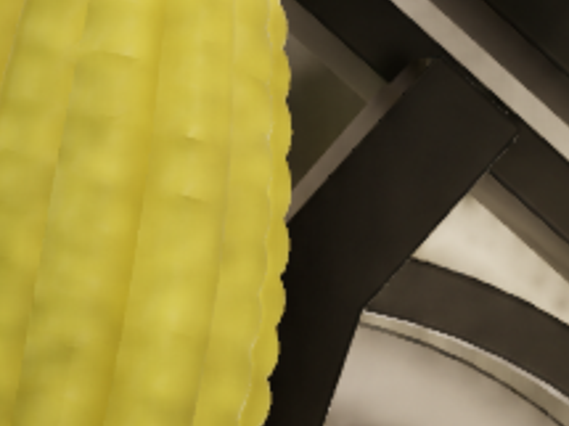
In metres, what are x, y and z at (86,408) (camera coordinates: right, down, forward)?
(-0.014, 0.014, 0.120)

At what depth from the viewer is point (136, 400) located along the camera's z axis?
121 millimetres

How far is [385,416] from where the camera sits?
16.9cm

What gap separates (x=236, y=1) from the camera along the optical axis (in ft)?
0.43

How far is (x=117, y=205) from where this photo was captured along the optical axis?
0.403 ft

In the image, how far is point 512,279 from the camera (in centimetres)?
17.1

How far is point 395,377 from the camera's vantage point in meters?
0.17

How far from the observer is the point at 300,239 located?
148mm

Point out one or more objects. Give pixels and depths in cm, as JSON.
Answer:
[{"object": "yellow corn plushy", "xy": [115, 342], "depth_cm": 12.2}]

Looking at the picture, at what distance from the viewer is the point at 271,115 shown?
0.13m
